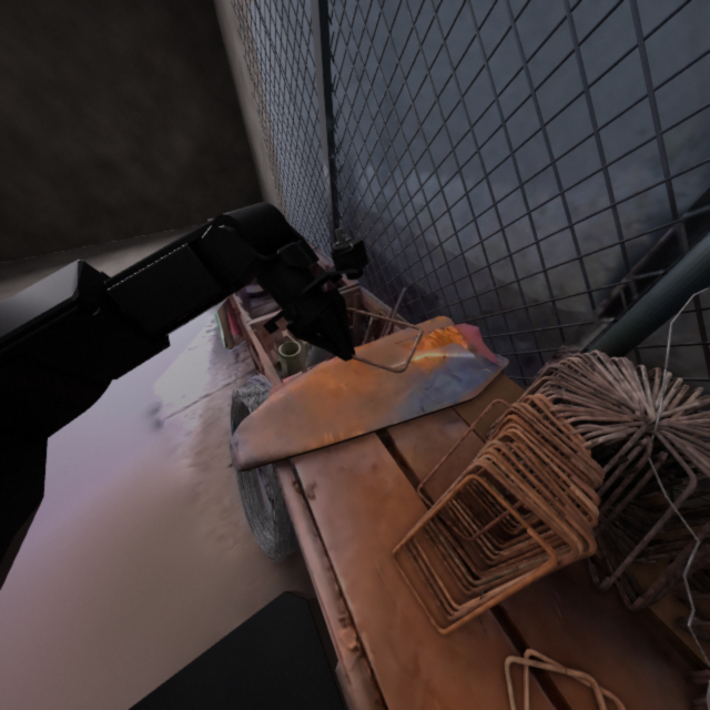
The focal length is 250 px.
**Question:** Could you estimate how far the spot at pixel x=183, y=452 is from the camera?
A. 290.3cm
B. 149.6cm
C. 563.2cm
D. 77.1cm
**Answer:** B

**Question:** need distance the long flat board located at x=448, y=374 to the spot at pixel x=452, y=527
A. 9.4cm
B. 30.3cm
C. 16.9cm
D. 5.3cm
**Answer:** B

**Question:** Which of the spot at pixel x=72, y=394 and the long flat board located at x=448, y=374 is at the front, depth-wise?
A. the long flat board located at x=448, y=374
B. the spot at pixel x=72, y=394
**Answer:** B

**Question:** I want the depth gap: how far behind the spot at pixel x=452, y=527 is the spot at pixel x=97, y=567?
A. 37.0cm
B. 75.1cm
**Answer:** B

